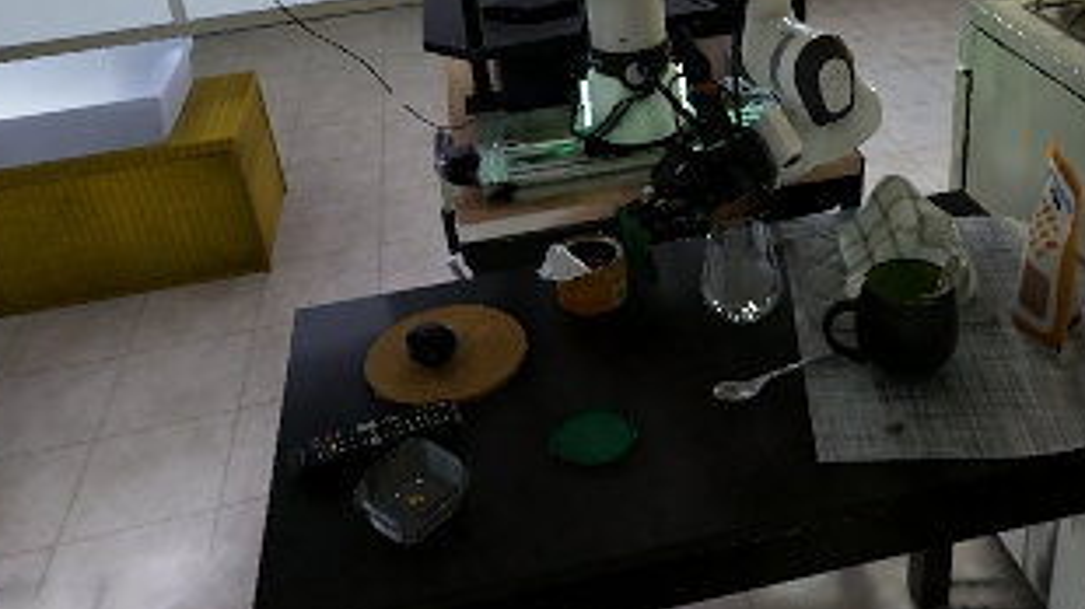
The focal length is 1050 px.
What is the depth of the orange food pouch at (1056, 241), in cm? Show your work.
True size ≈ 19.3 cm
Opposite edges: (1042, 342), (1067, 164)
Size in the image = √((1067 - 1042)² + (342 - 164)²) = 180 px
Distance = focal length × true size / size in the image = 1050 × 19.3 / 180 = 112.6 cm
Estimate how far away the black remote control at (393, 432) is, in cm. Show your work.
True size ≈ 17.0 cm
Opposite edges: (290, 467), (457, 412)
Size in the image = √((457 - 290)² + (467 - 412)²) = 176 px
Distance = focal length × true size / size in the image = 1050 × 17.0 / 176 = 101.4 cm
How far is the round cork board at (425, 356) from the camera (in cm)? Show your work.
True size ≈ 18.2 cm
Opposite edges: (364, 361), (524, 350)
Size in the image = √((524 - 364)² + (361 - 350)²) = 160 px
Distance = focal length × true size / size in the image = 1050 × 18.2 / 160 = 119.4 cm
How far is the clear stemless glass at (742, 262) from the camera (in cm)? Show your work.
True size ≈ 12.0 cm
Opposite edges: (742, 217), (742, 322)
Size in the image = 322 - 217 = 105 px
Distance = focal length × true size / size in the image = 1050 × 12.0 / 105 = 120.0 cm
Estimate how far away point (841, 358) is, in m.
1.130
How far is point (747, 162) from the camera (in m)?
1.258
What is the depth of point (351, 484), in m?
1.027
